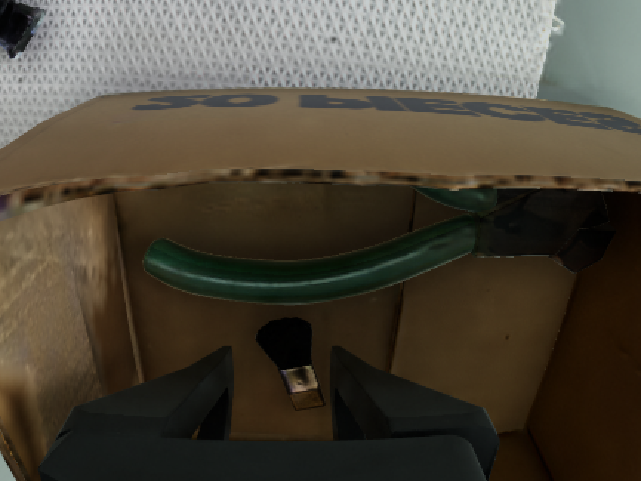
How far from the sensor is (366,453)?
2.97 inches

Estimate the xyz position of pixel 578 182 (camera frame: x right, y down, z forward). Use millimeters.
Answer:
(36, -8, 66)

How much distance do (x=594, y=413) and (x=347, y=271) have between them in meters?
0.095

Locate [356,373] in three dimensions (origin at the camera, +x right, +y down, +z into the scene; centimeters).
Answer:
(0.8, 3.1, 11.7)

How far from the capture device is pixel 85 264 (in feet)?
0.412

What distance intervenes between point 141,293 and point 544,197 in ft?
0.427

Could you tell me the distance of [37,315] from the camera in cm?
9.8

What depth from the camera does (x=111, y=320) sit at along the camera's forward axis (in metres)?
0.149

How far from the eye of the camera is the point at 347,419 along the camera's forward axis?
5.51 inches

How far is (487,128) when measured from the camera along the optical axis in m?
0.094

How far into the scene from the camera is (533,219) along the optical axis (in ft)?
0.451

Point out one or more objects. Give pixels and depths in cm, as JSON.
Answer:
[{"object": "green handled cutters", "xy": [558, 230], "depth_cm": 13.9}, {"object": "small black brush", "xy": [287, 344], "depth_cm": 16.9}]

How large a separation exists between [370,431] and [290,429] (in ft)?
0.352

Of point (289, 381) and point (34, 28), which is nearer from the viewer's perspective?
point (34, 28)

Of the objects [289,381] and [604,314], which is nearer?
[604,314]

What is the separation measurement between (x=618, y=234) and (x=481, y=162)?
99 millimetres

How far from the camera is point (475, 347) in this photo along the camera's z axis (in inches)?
6.78

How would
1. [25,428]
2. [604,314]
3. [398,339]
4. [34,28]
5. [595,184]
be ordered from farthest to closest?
[398,339] > [604,314] > [34,28] > [25,428] > [595,184]
